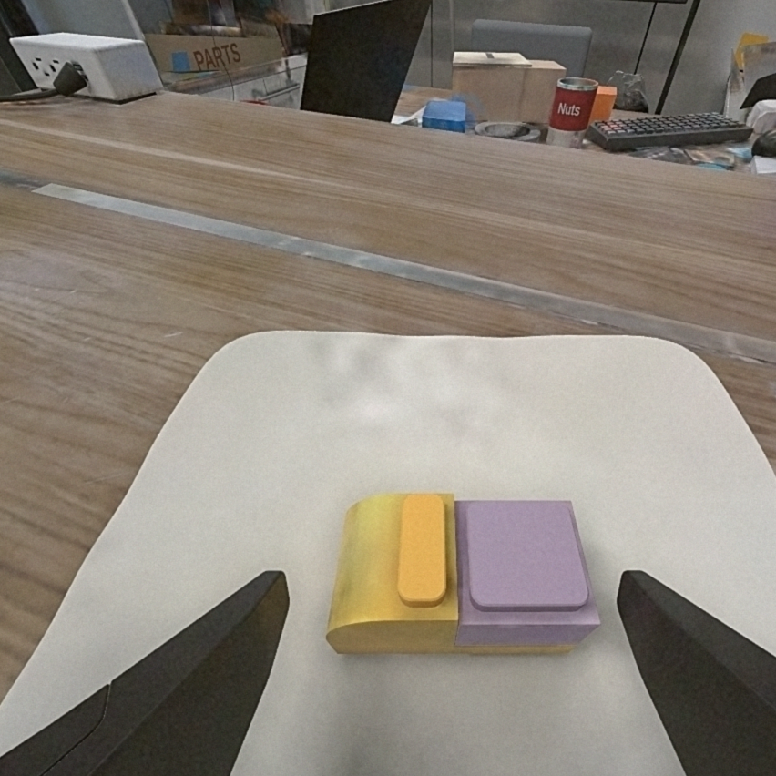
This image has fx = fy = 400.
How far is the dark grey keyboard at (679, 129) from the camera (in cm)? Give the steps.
Physical span: about 31.4 cm
Opposite edges: (588, 136), (745, 125)
Span in the image = sqrt((745 - 588)^2 + (136 - 125)^2) = 157 px
Distance = focal length * physical span / span in the image = 400 * 31.4 / 157 = 80.0 cm
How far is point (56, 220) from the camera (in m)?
0.29
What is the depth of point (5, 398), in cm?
18.1
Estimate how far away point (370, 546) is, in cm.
9.9
